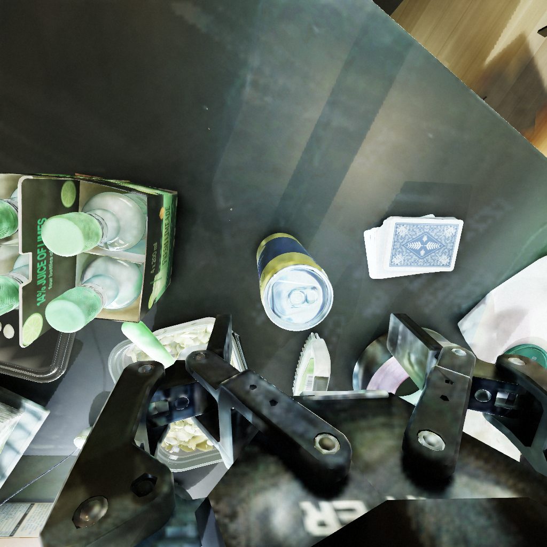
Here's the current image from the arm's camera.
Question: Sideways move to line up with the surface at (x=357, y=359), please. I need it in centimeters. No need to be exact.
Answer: From here, 11 cm right.

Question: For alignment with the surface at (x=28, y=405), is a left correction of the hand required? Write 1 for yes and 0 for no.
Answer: 1

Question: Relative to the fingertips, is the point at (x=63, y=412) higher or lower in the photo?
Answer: In the photo, the point at (x=63, y=412) appears lower than the fingertips.

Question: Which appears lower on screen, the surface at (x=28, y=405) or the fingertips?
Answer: In the image, the surface at (x=28, y=405) appears lower than the fingertips.

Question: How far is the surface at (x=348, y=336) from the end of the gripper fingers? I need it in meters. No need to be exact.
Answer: 0.26 m, roughly.

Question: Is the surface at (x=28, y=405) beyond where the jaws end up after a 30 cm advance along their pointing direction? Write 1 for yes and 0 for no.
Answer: 0

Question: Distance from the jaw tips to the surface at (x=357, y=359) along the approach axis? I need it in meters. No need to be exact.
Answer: Looks like 0.20 m.

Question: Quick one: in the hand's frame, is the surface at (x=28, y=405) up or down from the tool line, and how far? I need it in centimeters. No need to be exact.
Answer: Shift 18 cm down.

